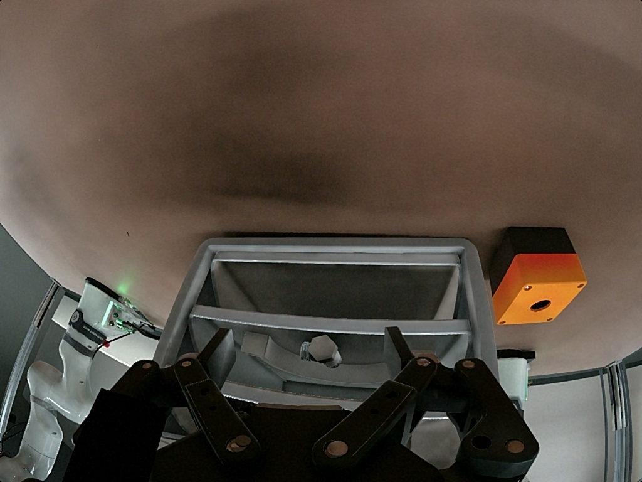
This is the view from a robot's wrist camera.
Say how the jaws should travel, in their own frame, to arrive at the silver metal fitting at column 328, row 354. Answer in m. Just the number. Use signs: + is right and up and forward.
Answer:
0.011, -0.053, 0.067
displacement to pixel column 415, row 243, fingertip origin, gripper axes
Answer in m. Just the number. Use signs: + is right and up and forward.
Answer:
0.090, 0.043, 0.094
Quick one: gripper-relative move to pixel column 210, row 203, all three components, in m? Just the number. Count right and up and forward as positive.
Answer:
-0.112, 0.079, 0.120
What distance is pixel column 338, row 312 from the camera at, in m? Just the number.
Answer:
0.359
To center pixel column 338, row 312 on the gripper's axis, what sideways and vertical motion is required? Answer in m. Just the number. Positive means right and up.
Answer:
0.024, -0.066
